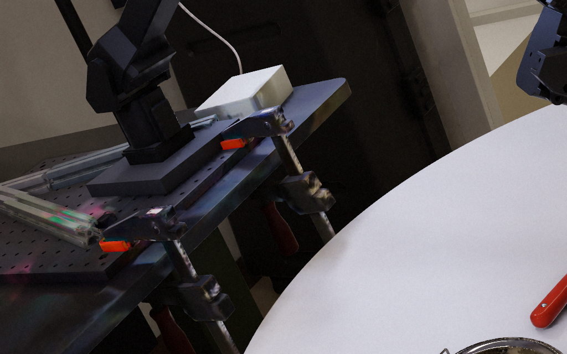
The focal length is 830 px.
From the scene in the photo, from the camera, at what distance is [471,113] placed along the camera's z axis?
2237 millimetres

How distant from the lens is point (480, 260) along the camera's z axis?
77.6cm

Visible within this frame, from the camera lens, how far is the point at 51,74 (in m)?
2.097

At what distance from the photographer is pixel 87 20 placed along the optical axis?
7.179 feet

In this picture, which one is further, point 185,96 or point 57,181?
point 185,96

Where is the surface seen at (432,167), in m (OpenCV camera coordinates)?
(0.180, -0.012, 1.003)

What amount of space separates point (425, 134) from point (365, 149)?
0.251 metres

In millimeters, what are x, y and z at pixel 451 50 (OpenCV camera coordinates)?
(439, -332, 2169)

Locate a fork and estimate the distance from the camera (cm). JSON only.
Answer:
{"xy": [546, 313], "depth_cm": 64.9}

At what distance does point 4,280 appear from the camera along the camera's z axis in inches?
34.93

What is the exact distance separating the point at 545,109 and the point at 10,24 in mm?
1431

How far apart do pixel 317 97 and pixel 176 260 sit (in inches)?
13.43

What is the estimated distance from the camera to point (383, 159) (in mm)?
2000

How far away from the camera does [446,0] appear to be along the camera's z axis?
2.104m

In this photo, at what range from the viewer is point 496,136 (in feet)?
3.314

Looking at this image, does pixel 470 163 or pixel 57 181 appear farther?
pixel 57 181

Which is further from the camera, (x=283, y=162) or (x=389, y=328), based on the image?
(x=283, y=162)

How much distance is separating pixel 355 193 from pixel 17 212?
1152mm
